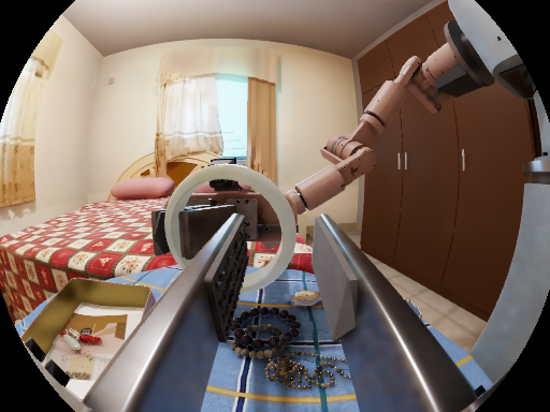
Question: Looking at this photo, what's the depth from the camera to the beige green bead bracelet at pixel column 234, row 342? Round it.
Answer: About 19 centimeters.

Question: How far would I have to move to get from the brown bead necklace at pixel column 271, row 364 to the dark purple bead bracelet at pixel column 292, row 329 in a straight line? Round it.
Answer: About 5 centimeters.

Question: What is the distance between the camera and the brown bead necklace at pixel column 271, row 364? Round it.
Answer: About 16 centimeters.

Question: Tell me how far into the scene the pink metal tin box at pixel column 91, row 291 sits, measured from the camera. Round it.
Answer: About 20 centimeters.

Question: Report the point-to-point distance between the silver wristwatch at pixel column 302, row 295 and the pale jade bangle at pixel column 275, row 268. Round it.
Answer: About 23 centimeters.

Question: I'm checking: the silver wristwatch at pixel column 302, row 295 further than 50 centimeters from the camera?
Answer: No.

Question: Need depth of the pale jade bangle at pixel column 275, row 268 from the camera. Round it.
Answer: About 10 centimeters.

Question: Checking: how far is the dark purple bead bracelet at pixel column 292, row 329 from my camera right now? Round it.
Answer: About 21 centimeters.

